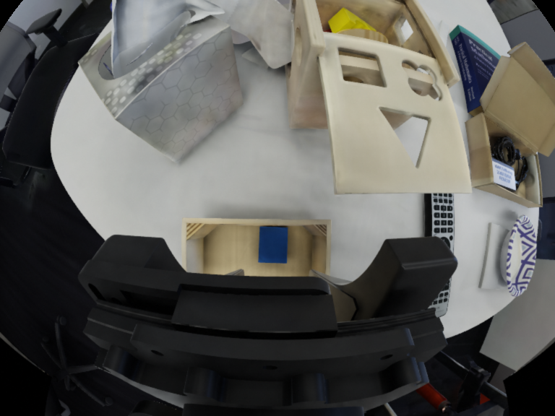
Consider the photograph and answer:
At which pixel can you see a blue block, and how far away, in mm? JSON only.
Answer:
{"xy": [275, 245], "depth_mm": 231}

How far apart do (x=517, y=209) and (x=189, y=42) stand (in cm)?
60.7

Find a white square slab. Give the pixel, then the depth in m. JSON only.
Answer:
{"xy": [493, 276], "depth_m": 0.259}

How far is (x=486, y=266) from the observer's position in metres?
0.259

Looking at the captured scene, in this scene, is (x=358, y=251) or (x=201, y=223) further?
(x=358, y=251)

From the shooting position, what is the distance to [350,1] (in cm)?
17.1

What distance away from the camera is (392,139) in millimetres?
132

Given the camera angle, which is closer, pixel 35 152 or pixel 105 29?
pixel 105 29

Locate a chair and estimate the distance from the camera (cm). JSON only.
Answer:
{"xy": [109, 399], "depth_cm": 81.3}

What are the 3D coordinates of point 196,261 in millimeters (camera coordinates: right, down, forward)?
(-82, 54, 215)

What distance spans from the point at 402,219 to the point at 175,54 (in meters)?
0.301

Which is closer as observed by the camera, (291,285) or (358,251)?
(291,285)

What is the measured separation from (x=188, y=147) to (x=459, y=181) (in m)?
0.271

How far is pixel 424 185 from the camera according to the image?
131 mm

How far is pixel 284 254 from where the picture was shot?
0.229 metres

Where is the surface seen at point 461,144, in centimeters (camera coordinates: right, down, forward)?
(15.1, -5.2, 13.8)

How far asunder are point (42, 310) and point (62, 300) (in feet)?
1.095

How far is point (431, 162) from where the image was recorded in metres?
0.133

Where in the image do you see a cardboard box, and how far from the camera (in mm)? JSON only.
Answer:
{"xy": [506, 110], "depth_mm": 222}

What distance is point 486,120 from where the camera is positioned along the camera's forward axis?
25.0 centimetres

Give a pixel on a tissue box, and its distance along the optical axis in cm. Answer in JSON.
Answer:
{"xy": [168, 105], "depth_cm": 15.9}

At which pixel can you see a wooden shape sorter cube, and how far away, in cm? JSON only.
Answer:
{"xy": [355, 142], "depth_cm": 13.0}

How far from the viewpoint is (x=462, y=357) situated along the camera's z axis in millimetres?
1002
